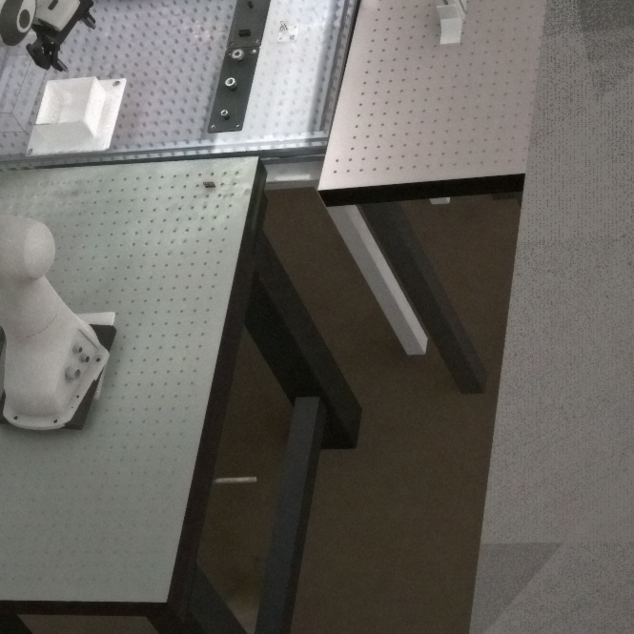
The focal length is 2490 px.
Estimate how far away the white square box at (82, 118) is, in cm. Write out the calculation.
Physical size ≈ 15.4 cm
Endpoints: (38, 107), (114, 126)
Size in pixels = √((114 − 38)² + (126 − 107)²) = 78 px
Distance from the camera = focal length × physical size / size in pixels = 2490 × 15.4 / 78 = 491.6 cm
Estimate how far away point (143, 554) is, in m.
4.10
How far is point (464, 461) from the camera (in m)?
4.93
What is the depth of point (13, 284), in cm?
411.5
